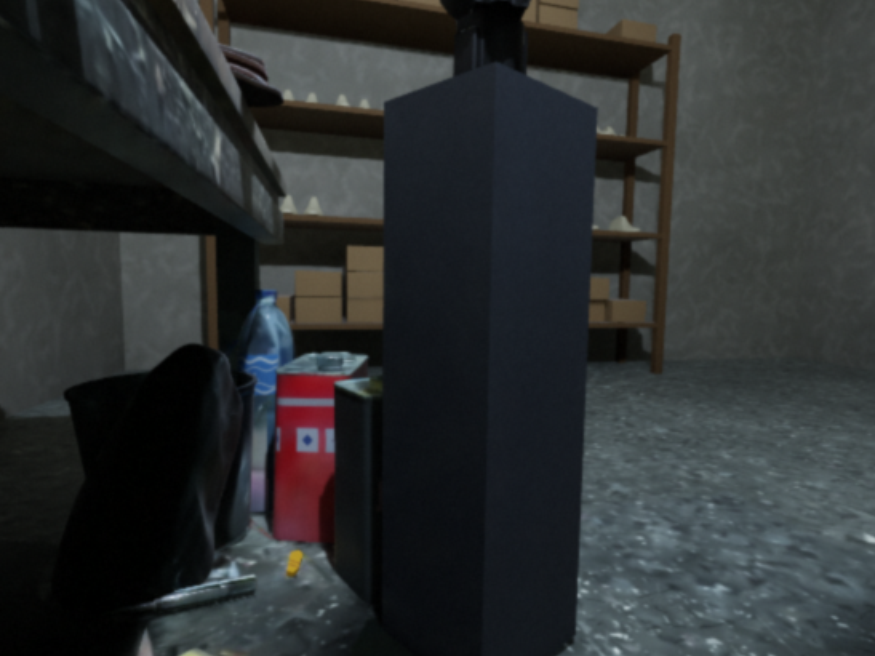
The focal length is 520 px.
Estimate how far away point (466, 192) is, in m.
0.415
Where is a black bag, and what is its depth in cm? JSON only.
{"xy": [155, 488], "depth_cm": 50.2}
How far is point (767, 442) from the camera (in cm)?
135.8
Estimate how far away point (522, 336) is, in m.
0.434
